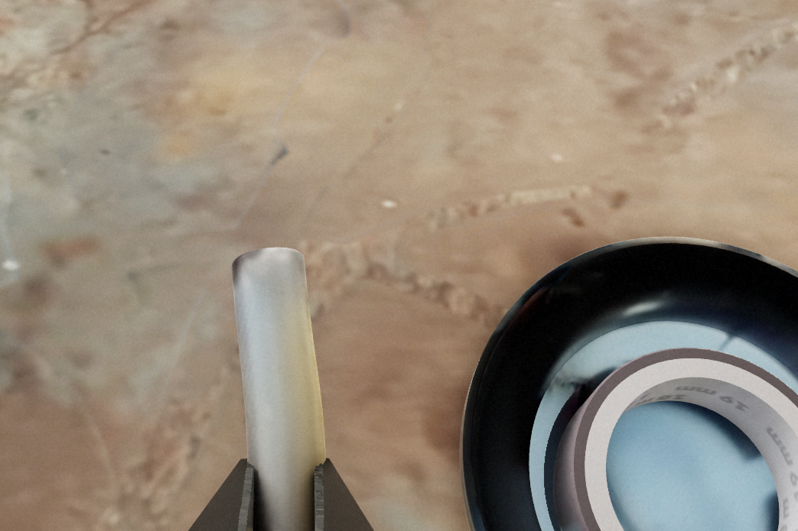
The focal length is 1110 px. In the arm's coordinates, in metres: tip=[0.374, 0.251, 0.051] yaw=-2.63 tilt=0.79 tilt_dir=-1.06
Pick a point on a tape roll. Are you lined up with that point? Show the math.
Tape roll: pixel (770, 423)
Spot straight below the gripper: (291, 526)
Offset right in the picture ≈ 0.098 m
Offset up in the picture ≈ 0.019 m
Picture right, in the arm's axes = (cos(yaw), sin(yaw)) = (cos(-2.63), sin(-2.63)) = (-0.872, -0.490)
Picture up, in the arm's axes = (-sin(yaw), cos(yaw)) = (0.490, -0.872)
Move = offset right × picture right + offset up × picture up = 0.098 × (-0.872, -0.490) + 0.019 × (0.490, -0.872) = (-0.076, -0.065) m
New position = tip + move = (0.374, 0.251) + (-0.076, -0.065) = (0.298, 0.186) m
Length of the move = √((-0.076)² + (-0.065)²) = 0.100 m
Lined up (within 0.02 m)? 0.100 ≥ 0.02, so no
